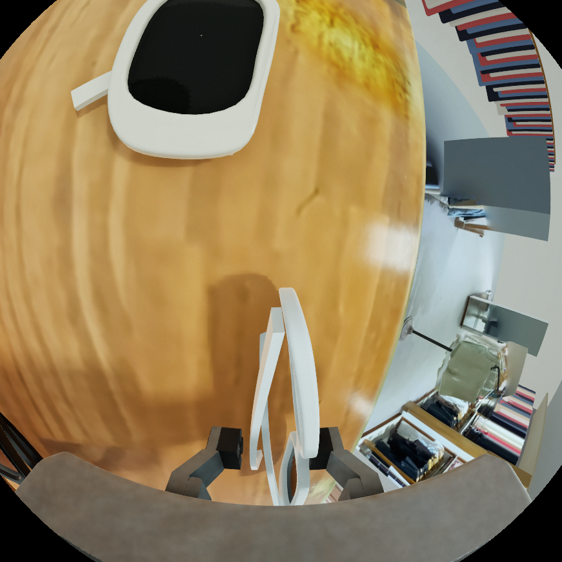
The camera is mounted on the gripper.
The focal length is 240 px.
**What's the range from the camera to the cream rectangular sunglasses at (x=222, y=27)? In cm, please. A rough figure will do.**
4 centimeters.

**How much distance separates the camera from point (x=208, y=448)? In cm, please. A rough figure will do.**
9 centimeters.

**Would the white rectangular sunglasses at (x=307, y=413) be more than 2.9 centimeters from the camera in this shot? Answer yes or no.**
Yes.

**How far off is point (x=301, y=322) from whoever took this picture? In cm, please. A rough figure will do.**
7 centimeters.

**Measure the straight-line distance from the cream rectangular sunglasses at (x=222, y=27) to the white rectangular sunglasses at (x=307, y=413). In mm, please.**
123 millimeters.

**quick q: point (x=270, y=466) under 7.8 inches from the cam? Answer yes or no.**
Yes.

